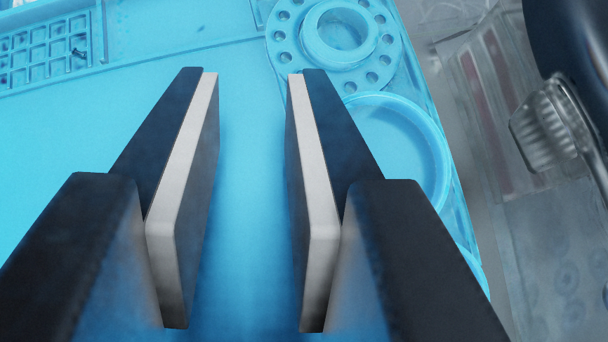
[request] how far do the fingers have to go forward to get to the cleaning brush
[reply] 1.3 cm
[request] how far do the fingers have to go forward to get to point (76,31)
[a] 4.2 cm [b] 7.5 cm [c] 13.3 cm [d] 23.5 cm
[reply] [a] 4.2 cm
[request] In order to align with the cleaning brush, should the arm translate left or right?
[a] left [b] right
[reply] [b] right
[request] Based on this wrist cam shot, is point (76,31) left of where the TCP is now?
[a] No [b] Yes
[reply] [b] Yes
